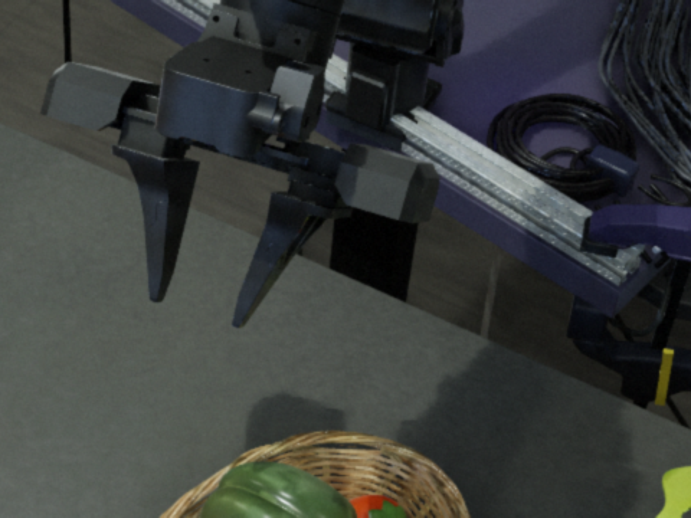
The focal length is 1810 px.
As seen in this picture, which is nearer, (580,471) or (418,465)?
(418,465)

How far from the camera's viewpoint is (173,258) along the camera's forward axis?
0.886 metres

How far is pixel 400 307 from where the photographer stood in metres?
1.207

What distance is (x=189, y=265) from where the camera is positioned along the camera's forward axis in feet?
3.993

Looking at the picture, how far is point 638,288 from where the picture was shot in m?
1.231

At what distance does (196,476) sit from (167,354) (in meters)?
0.098

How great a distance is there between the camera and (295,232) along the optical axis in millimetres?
850

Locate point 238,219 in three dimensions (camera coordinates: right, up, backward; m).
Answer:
(-0.149, 0.055, -2.521)

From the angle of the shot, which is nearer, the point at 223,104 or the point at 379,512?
the point at 223,104

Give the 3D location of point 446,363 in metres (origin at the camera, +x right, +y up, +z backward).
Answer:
(0.066, -0.068, -1.177)

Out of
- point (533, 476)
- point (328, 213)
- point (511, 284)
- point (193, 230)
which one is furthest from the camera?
point (511, 284)

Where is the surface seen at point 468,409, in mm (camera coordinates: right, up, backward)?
(78, -96, -1153)

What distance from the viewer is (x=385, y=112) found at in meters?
1.253

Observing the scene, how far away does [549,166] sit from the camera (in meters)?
1.244

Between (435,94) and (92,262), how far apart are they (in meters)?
0.274

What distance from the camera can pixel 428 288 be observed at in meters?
2.463

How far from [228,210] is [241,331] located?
1358 mm

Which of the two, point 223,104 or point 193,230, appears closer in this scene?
point 223,104

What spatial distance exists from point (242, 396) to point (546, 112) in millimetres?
328

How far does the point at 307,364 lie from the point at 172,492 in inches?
5.21

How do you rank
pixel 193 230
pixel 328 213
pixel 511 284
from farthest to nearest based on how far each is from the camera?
1. pixel 511 284
2. pixel 193 230
3. pixel 328 213

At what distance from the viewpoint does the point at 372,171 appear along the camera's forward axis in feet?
2.711

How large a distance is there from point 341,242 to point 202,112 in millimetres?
770
